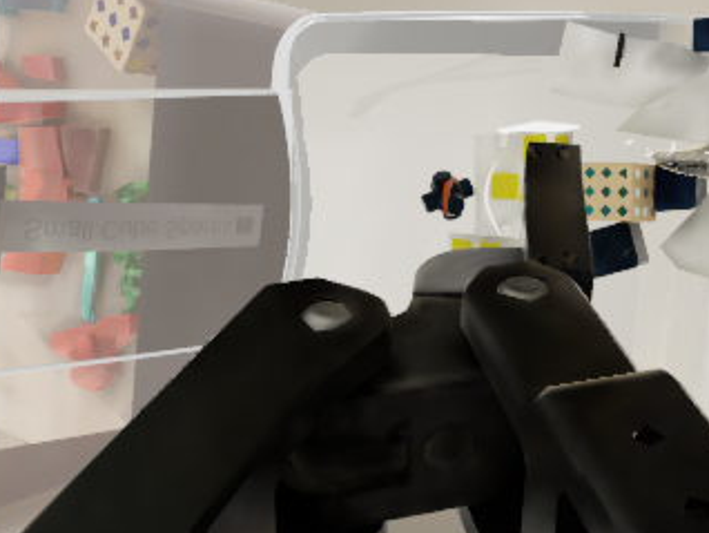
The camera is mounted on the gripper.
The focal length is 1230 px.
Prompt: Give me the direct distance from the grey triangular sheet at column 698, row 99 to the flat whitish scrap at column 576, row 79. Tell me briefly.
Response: roughly 0.068 m

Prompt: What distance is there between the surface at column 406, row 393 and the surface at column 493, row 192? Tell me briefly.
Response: About 0.537 m apart.

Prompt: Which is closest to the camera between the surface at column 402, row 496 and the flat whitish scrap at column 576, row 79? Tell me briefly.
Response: The closer one is the surface at column 402, row 496.

